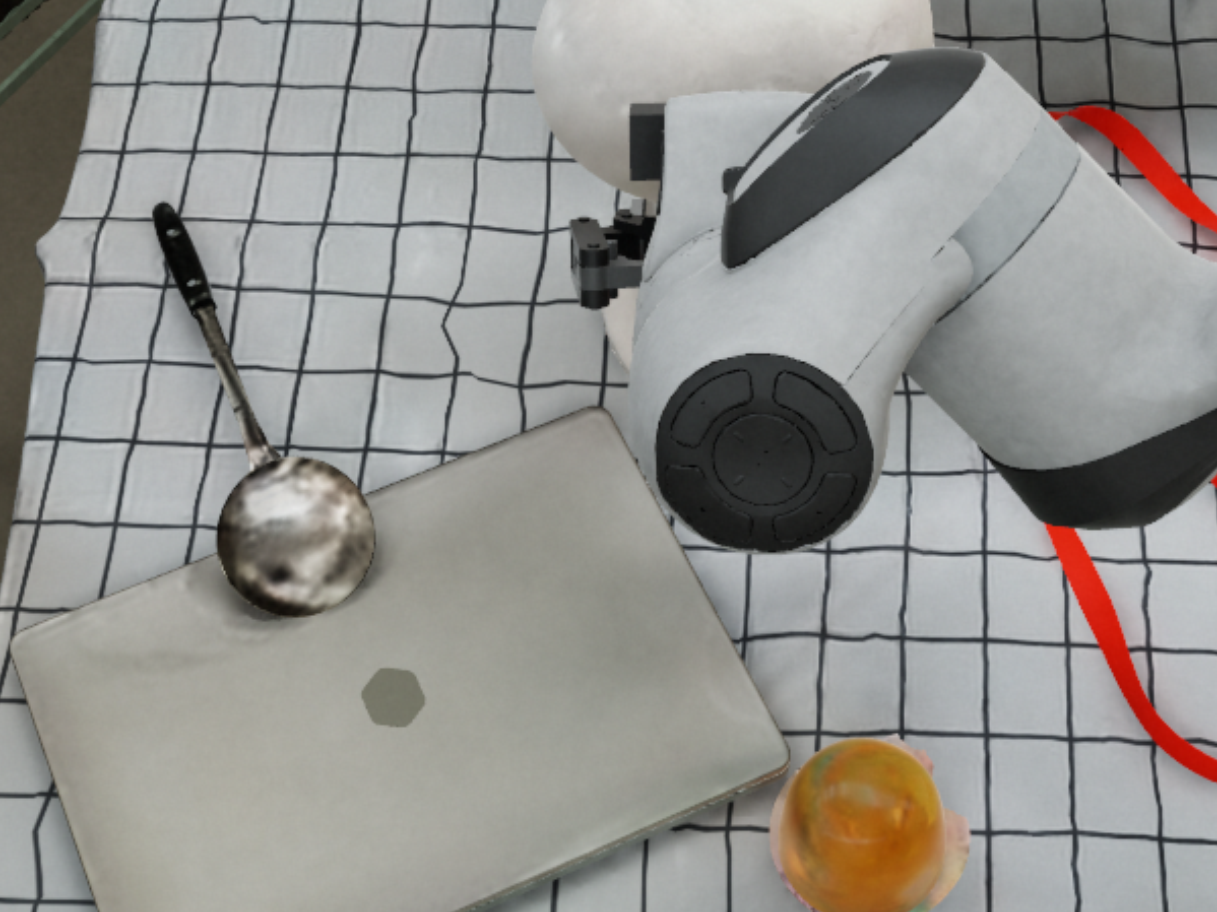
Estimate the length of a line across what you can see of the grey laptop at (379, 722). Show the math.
True span: about 30.1 cm
Edge pixels: (75, 843), (706, 594)
Span in pixels = sqrt((706 - 75)^2 + (843 - 594)^2) = 678 px
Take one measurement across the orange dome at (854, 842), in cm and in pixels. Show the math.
True span: about 8.2 cm
Edge pixels: (784, 885), (938, 792)
Span in pixels = sqrt((938 - 784)^2 + (885 - 792)^2) = 180 px
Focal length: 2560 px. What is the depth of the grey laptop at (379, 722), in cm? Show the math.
Distance from the camera = focal length * true span / span in pixels = 2560 * 30.1 / 678 = 113.7 cm
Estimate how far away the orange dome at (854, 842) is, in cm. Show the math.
Distance from the camera = focal length * true span / span in pixels = 2560 * 8.2 / 180 = 116.6 cm
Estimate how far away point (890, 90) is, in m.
0.83
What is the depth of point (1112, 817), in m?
1.13
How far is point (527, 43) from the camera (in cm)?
141.8
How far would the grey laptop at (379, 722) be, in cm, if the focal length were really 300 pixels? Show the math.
Distance from the camera = focal length * true span / span in pixels = 300 * 30.1 / 678 = 13.3 cm
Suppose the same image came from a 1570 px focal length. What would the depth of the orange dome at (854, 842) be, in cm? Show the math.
Distance from the camera = focal length * true span / span in pixels = 1570 * 8.2 / 180 = 71.5 cm
